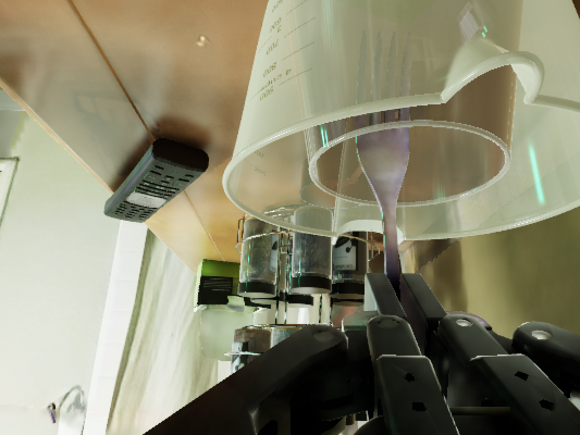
Q: the point at (269, 50) further from lens than the spice jar near (318, 263)
A: No.
Q: The black remote control near (170, 157) is how far from the camera?
A: Approximately 38.7 cm.
Q: How far away from the viewer does the point at (28, 368) sit?
A: Approximately 160.6 cm.
Q: camera to the point at (115, 397) distance pls
A: Approximately 139.6 cm.
Q: If I'm looking through this camera, how far away is the point at (42, 284)?
A: Approximately 170.0 cm.
